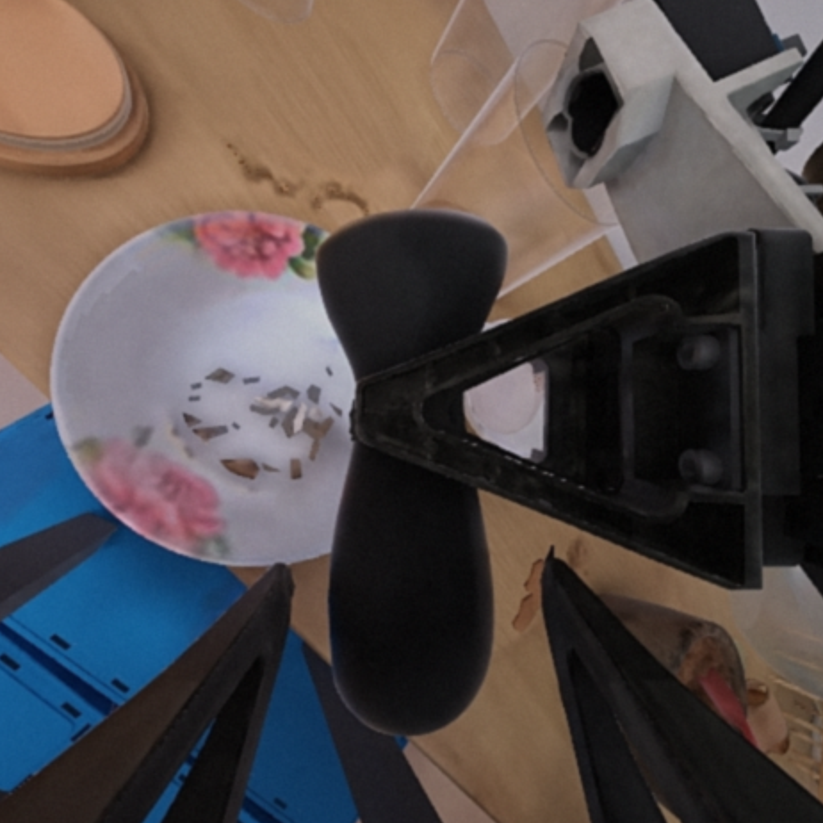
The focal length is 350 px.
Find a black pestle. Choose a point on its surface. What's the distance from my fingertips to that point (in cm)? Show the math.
Where the fingertips would meet: pixel (418, 576), depth ~ 9.7 cm
Black pestle: pixel (389, 526), depth ~ 7.8 cm
Ahead = object depth - fingertip depth = 7.8 - 9.7 = -1.9 cm
Right of the fingertips ~ -0.6 cm
Down from the fingertips ~ -1.9 cm
Distance = sqrt(ahead**2 + right**2 + down**2) = sqrt((-1.9)**2 + (-0.6)**2 + (-1.9)**2) = 2.8 cm
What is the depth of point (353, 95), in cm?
28.8
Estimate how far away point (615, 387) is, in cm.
12.1
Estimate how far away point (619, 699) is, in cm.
6.0
